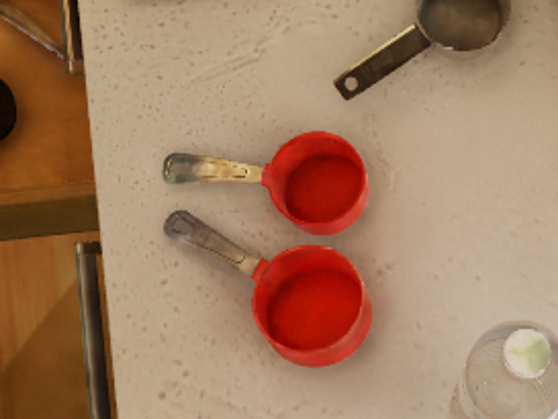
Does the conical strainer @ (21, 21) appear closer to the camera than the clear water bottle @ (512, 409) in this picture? Nope.
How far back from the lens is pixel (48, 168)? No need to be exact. 2.7 m.
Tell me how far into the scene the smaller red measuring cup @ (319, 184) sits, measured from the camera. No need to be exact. 2.4 m.
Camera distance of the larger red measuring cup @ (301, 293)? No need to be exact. 2.4 m.
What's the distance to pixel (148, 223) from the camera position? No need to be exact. 2.4 m.
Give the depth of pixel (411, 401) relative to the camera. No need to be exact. 2.4 m.
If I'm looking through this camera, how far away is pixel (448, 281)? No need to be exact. 2.4 m.
